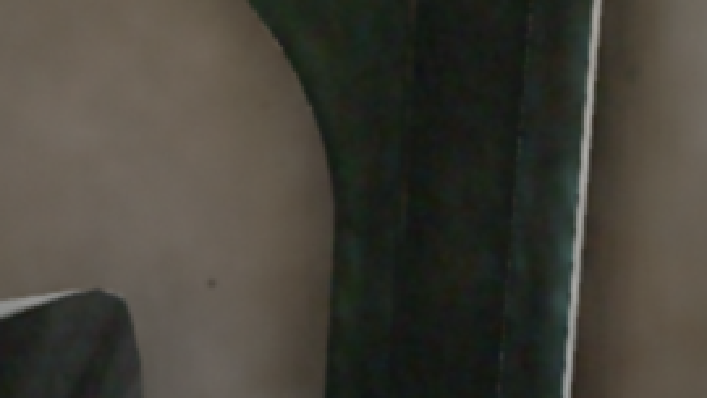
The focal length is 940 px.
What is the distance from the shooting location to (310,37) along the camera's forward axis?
0.281 feet

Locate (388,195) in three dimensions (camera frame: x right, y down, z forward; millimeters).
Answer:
(3, 0, 83)

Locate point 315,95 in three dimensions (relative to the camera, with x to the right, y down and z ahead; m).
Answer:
(-0.003, -0.009, 0.085)

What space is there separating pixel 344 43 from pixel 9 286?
2.18 inches

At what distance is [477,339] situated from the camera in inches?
3.27

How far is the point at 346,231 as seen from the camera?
0.274 ft

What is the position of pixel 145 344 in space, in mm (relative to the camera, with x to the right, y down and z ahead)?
(-23, 16, 111)

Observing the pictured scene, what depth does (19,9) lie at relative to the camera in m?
0.118

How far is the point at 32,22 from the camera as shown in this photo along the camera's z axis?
0.387 ft

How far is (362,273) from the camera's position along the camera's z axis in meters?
0.083

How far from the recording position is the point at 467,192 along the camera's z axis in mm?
84

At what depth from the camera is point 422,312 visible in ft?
0.277

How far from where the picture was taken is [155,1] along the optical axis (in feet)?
0.373
